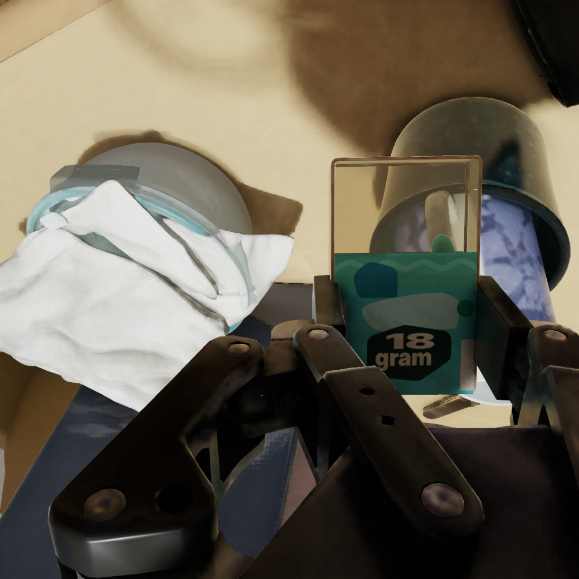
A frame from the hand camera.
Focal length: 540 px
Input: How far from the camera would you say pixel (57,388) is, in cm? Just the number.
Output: 122.7
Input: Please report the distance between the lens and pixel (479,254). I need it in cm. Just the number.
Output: 15.8
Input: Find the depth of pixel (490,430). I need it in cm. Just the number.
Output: 9.9
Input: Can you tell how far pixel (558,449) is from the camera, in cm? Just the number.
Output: 8.9
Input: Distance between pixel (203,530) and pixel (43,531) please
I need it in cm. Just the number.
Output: 34.6
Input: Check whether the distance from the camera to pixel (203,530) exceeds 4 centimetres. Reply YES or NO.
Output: YES.
